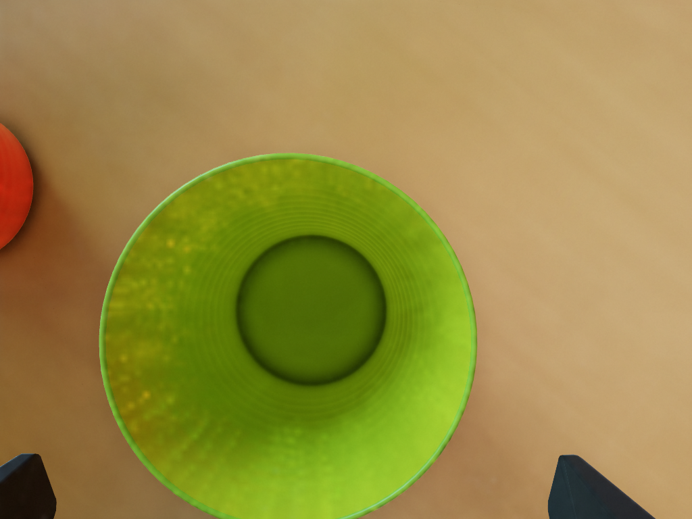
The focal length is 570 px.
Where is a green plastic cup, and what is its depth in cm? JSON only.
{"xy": [357, 298], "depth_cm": 19.4}
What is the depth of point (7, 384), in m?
0.197
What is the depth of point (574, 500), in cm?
9.2
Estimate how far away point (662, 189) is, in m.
0.198
